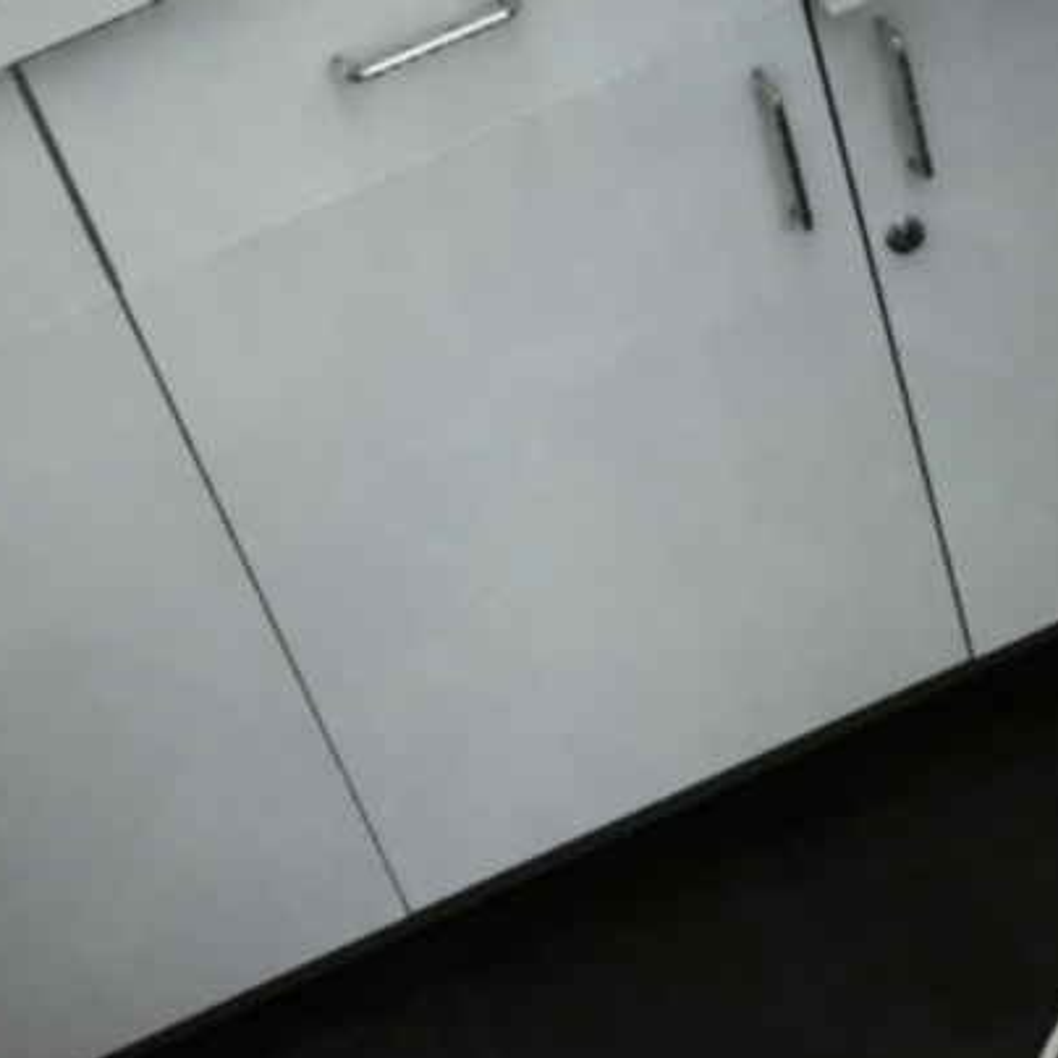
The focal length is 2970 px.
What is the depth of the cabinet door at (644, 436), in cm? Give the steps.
Actual size ≈ 42.5 cm
Edge pixels: (262, 595), (887, 335)
Size in the image = √((887 − 262)² + (595 − 335)²) = 677 px
Depth = focal length × actual size ÷ size in the image = 2970 × 42.5 ÷ 677 = 186.4 cm
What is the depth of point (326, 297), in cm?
172.7
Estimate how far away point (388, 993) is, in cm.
213.3
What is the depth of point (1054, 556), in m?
2.03
